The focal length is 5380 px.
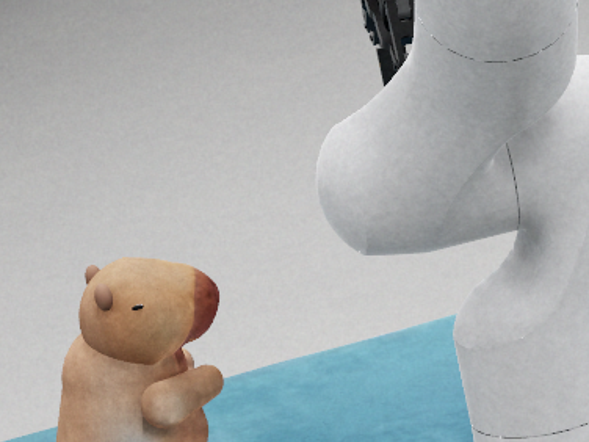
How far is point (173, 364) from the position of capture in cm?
421.4

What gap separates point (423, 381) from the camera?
4.36 metres

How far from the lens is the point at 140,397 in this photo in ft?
13.77

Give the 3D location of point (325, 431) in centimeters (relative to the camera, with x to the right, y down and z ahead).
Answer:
(2.4, 16.8, 429.6)

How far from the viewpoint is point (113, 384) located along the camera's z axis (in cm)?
419.4

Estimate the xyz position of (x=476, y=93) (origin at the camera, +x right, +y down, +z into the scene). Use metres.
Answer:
(0.123, -0.086, 3.612)

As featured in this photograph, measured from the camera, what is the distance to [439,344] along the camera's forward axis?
4.44 meters

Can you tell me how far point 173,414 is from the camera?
13.679ft

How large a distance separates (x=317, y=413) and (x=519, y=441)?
1.885 feet

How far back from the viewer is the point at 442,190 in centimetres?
369.4

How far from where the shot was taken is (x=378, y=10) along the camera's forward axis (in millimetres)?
4043

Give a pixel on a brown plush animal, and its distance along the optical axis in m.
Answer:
(143,391), 4.197 m
